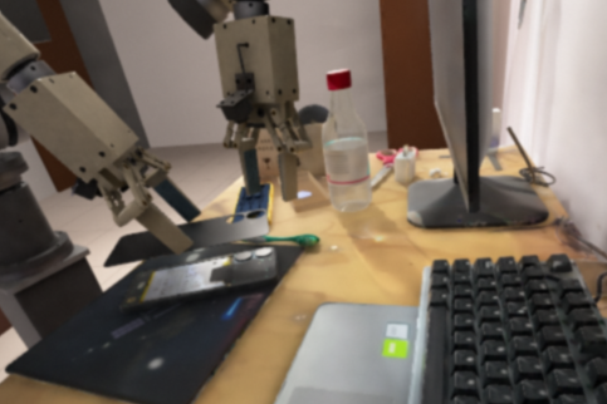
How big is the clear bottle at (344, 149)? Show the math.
True span ≈ 17.0 cm
Edges: (339, 89), (351, 211)
Apparent span = √((351 − 339)² + (211 − 89)²) = 123 px
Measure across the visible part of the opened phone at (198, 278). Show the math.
True span ≈ 17.3 cm
Edges: (125, 293), (276, 263)
Apparent span = √((276 − 125)² + (293 − 263)²) = 154 px
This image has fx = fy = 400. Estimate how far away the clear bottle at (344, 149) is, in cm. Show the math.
Depth = focal length × true span / apparent span = 400 × 17.0 / 123 = 55.3 cm
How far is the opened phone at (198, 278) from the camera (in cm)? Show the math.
Depth = focal length × true span / apparent span = 400 × 17.3 / 154 = 44.9 cm
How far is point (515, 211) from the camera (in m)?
0.512
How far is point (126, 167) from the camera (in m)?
0.372
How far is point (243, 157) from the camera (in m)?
0.485
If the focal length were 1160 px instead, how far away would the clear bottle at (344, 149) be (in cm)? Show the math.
Depth = focal length × true span / apparent span = 1160 × 17.0 / 123 = 160.3 cm
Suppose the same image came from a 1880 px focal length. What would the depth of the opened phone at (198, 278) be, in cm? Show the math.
Depth = focal length × true span / apparent span = 1880 × 17.3 / 154 = 211.2 cm
